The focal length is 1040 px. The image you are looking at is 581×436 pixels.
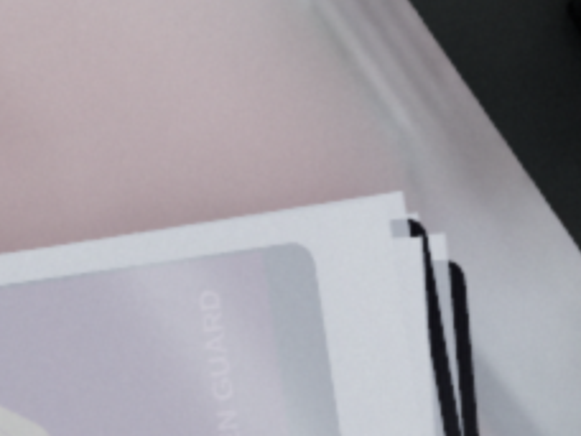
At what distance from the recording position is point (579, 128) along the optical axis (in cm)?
78.5

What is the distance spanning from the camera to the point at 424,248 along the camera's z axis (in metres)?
0.259

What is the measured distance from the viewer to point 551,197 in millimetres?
779

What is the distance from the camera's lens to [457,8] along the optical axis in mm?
781

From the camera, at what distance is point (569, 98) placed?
78.6 cm

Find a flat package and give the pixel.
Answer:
(439, 251)
